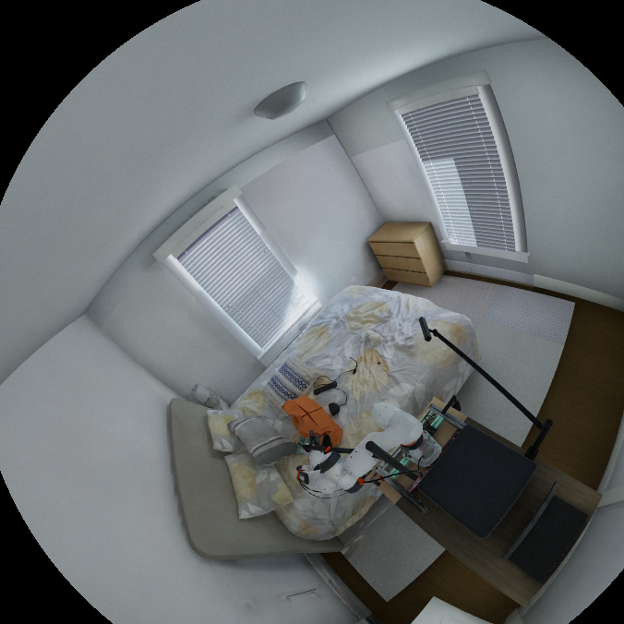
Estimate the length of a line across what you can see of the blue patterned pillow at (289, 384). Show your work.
Physical size ≈ 46.2 cm
Edge pixels: (272, 405), (306, 364)
Size in pixels = √((306 - 272)² + (405 - 364)²) = 53 px
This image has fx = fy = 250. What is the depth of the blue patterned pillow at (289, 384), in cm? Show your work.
Depth = focal length × physical size / size in pixels = 250 × 46.2 / 53 = 217.9 cm
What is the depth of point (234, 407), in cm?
237.0
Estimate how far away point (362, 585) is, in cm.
128.2
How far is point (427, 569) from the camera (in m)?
1.188
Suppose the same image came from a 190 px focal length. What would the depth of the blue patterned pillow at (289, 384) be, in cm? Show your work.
Depth = focal length × physical size / size in pixels = 190 × 46.2 / 53 = 165.6 cm
